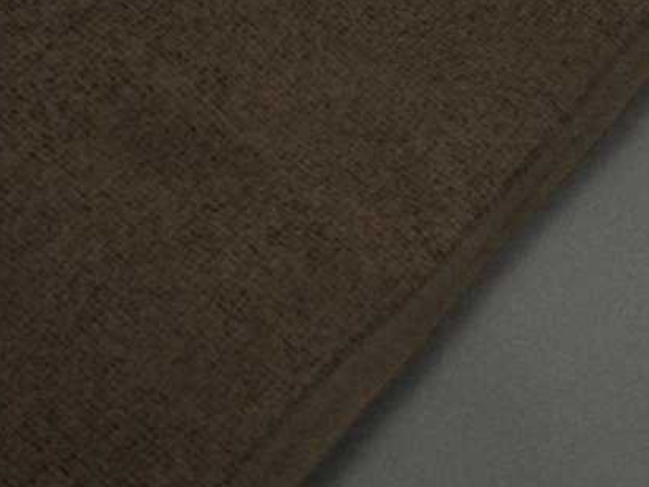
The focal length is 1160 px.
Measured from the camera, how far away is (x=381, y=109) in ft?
0.939

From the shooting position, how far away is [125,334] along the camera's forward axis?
261mm

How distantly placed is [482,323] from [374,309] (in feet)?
0.102

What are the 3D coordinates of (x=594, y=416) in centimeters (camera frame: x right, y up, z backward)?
(6.6, -4.2, -27.8)

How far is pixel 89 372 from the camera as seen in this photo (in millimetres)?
257

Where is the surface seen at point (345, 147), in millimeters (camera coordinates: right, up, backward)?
(5, 24, -286)

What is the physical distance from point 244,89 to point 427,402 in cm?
8.7

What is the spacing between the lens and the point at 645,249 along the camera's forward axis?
0.977ft

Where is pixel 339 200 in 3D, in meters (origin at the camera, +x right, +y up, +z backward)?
(0.004, 0.010, -0.277)

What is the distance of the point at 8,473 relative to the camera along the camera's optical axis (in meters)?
0.245

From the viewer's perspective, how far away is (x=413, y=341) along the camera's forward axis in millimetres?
270

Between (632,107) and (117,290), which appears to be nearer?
(117,290)

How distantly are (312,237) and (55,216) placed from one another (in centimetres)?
5.9

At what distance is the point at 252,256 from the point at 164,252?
20mm

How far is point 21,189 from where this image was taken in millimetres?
270

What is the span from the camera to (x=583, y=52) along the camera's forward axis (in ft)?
1.001

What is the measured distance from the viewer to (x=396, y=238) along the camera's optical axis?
10.79 inches

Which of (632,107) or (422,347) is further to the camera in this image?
(632,107)

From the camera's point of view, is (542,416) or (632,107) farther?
(632,107)

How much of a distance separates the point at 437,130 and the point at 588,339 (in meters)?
0.064

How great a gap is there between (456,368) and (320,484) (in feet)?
0.144
